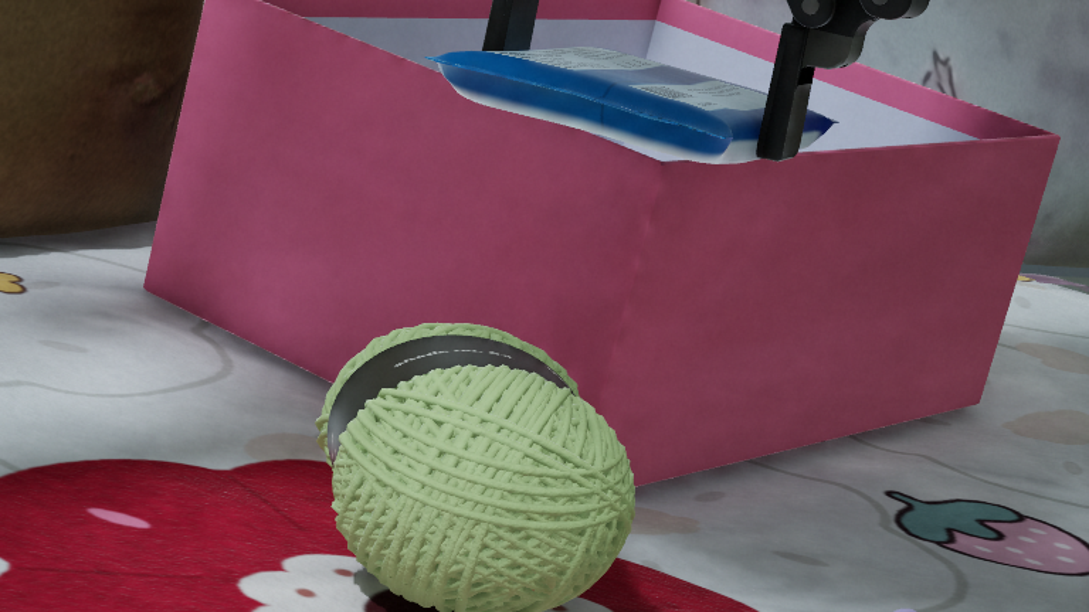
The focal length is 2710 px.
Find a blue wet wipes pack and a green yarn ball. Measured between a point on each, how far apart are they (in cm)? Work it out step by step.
Blue wet wipes pack: pixel (667, 97), depth: about 72.2 cm
Green yarn ball: pixel (453, 422), depth: about 69.0 cm
Offset in the image plane: about 10.2 cm
Depth offset = 72.2 - 69.0 = 3.2 cm
Straight-line distance = sqrt(offset in the image plane^2 + depth offset^2) = sqrt(10.2^2 + 3.2^2) = 10.7 cm
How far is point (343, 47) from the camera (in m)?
0.90
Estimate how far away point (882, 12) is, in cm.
72.9
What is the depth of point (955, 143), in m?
0.98
